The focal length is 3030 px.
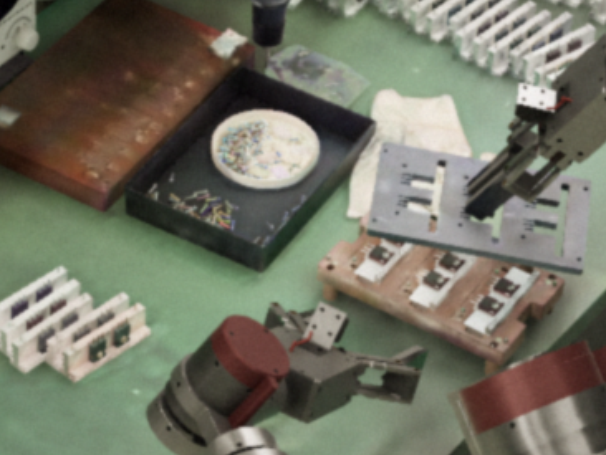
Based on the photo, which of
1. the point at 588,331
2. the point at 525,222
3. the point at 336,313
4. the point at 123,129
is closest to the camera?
the point at 336,313

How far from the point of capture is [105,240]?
2.860 metres

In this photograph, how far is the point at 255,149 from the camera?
295.5cm

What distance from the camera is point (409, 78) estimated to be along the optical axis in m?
3.063

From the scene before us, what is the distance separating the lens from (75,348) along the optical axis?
2711mm

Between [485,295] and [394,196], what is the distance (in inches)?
4.86

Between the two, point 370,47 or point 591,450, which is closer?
point 591,450

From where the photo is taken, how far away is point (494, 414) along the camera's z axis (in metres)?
1.985

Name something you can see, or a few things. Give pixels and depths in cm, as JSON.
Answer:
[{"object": "rectangular plate", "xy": [388, 207], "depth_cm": 275.3}, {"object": "black tray", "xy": [192, 146], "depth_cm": 296.3}, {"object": "silver heat sink bar", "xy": [449, 268], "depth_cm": 279.6}, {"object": "reddish-brown fixture", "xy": [346, 252], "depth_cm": 280.8}]

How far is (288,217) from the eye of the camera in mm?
2894

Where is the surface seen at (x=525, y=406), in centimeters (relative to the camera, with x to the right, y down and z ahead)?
(14.5, 11.7, 197.5)

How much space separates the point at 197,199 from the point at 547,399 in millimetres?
976

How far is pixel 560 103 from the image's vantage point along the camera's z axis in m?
2.651

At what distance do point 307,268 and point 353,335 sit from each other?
9.7cm

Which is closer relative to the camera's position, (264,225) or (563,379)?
(563,379)

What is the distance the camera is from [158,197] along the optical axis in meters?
2.905

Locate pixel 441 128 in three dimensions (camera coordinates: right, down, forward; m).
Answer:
(0.137, -0.098, 2.999)

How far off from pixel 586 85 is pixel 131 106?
0.531 metres
